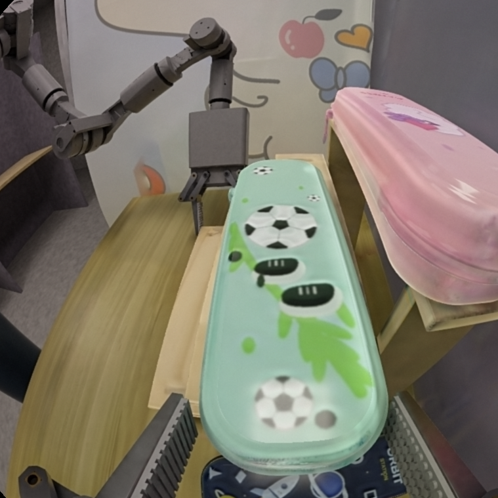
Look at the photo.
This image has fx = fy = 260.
find the forward offset of the point at 197,247 from the fingertips along the tool axis
Use a full sentence.
In the gripper's forward direction, the gap from the tips to the point at 197,247 measures 283 mm.
How far sideways must you move the gripper to be aligned with the point at 197,247? Use a full sentence.
To be in line with the point at 197,247, the fingertips should slide 135 mm to the left.
Please find the distance between the point at 349,474 and the gripper's fingertips. Use a full sentence.
The Euclidean distance from the gripper fingertips to the point at 349,474 is 160 mm.
How far from the camera would you say the point at 295,233 is? Use a full sentence.
Relative to the camera, the point at 295,233 sits at a depth of 135 mm.
Report the point at 197,247's offset above or below the gripper's aim line in the gripper frame. Use a full sentence.
The up/down move of the end effector in its own frame that lines it up with the point at 197,247 is 30 mm up.
How far should the hand move laterally to line up with the point at 295,233? Use a full sentence.
Laterally, the point at 295,233 lies away from the gripper tips by 3 mm to the right.
